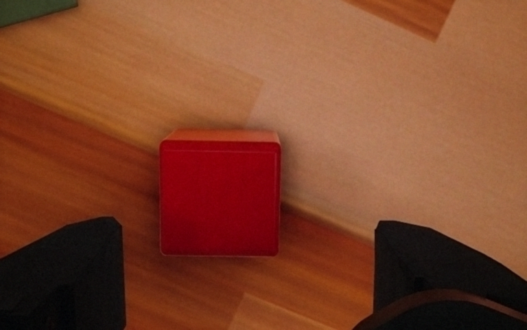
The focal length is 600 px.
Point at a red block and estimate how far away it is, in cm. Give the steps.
Position in the image: (220, 181)
Endpoints: (159, 192), (280, 193)
Span in pixels = √((280 − 159)² + (193 − 192)²) = 121 px
Real span ≈ 2.9 cm
Distance from the camera = focal length × real span ÷ span in pixels = 600 × 2.9 ÷ 121 = 14.4 cm
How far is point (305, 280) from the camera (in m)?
0.18
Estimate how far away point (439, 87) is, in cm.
17.4
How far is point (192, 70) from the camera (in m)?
0.17
